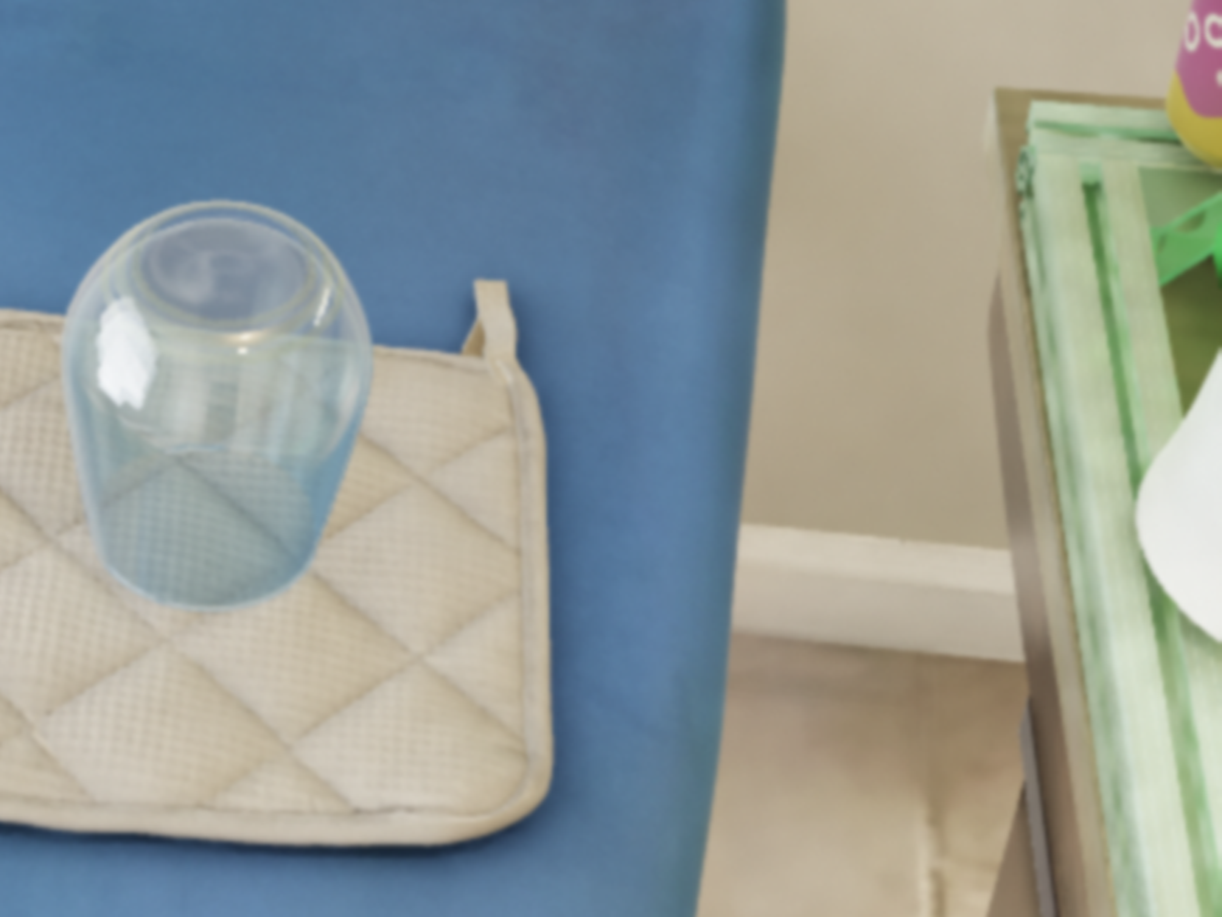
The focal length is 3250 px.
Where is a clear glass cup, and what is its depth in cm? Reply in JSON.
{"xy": [194, 301], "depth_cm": 90.4}
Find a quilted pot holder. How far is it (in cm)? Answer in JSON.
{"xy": [57, 727], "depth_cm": 93.1}
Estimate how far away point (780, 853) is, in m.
2.100
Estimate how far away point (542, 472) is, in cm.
102.2
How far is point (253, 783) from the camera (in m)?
0.924
